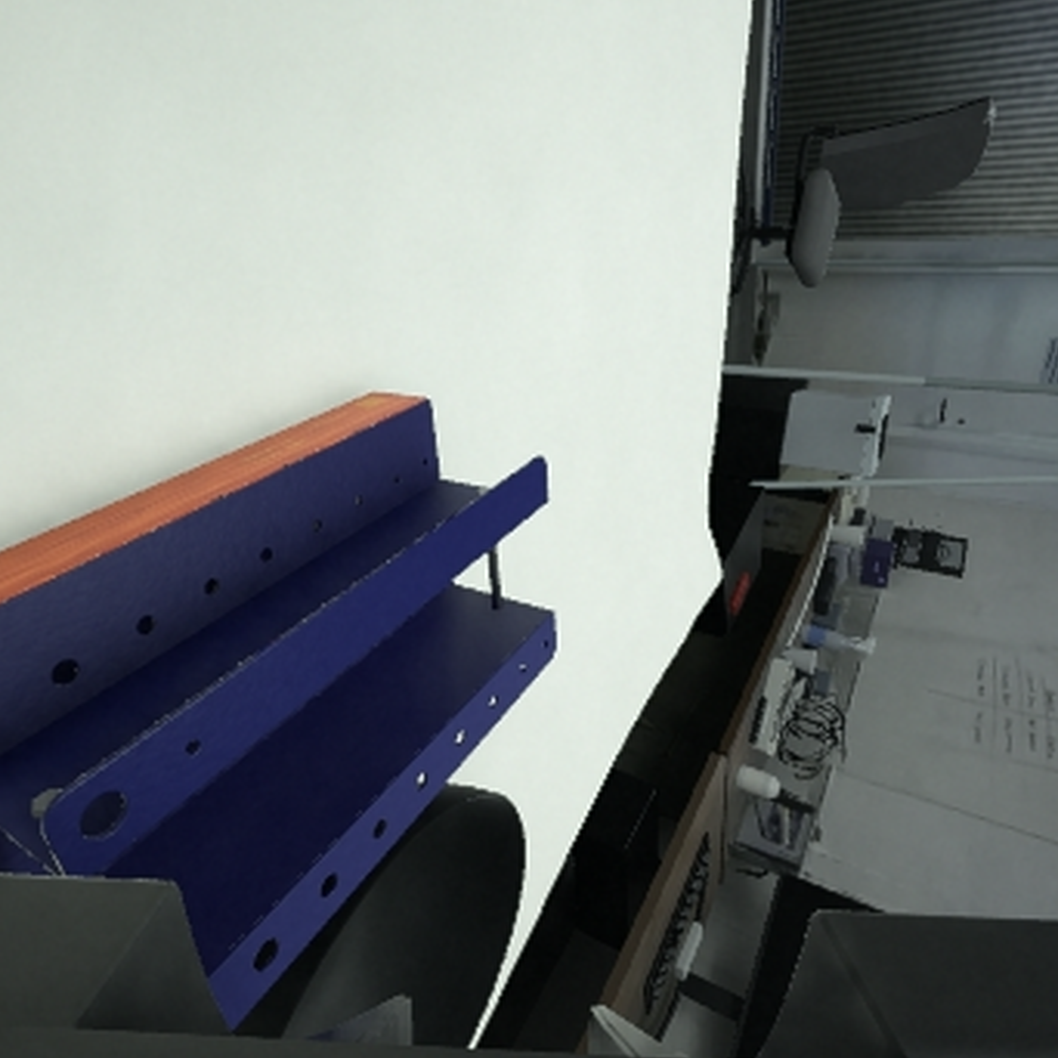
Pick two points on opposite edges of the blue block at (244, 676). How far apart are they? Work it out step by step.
True span ≈ 13.1 cm
Edges: (161, 482), (341, 902)
Span in the image = √((341 - 161)² + (902 - 482)²) = 457 px
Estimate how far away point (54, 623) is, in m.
0.175
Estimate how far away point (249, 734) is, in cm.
16.7
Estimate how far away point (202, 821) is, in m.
0.212
